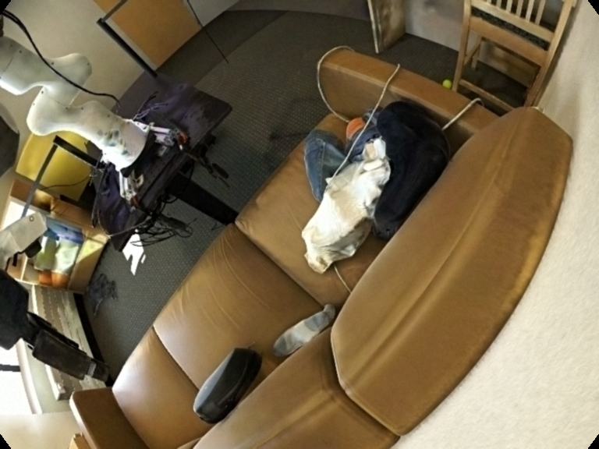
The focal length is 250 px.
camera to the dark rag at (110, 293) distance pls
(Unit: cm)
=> 164.7 centimetres
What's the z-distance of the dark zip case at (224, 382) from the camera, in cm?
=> 53.4 centimetres
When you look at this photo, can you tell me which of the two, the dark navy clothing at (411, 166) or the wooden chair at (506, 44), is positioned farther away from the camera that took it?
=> the wooden chair
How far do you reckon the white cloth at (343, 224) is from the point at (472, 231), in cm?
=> 39.2 centimetres
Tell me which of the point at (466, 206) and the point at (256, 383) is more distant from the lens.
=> the point at (256, 383)
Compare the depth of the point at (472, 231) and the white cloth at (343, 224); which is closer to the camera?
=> the point at (472, 231)
